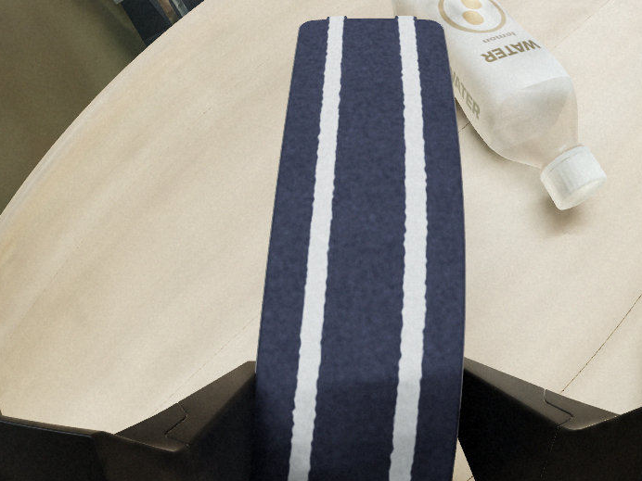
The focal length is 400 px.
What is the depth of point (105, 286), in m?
0.271
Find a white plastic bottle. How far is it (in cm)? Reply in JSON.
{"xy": [490, 75], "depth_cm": 15.9}
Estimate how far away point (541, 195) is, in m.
0.193
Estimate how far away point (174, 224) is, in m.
0.262
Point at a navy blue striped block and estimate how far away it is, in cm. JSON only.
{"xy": [394, 174], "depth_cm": 9.8}
